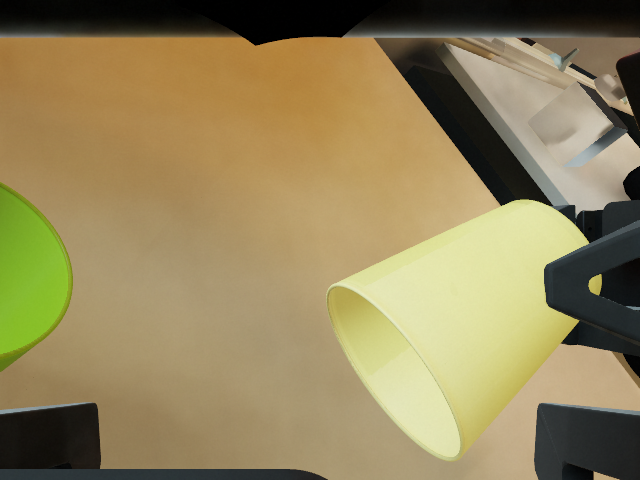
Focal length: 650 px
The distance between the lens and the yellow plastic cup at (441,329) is 8.2 in.
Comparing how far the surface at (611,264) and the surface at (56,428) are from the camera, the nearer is the surface at (56,428).
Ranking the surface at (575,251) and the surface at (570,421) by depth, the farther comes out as the surface at (575,251).
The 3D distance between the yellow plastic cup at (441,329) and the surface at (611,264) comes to 2.8 in.
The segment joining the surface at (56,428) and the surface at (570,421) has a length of 3.5 in.
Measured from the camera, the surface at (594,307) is 9.0 in away.
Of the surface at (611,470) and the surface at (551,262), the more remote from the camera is the surface at (551,262).
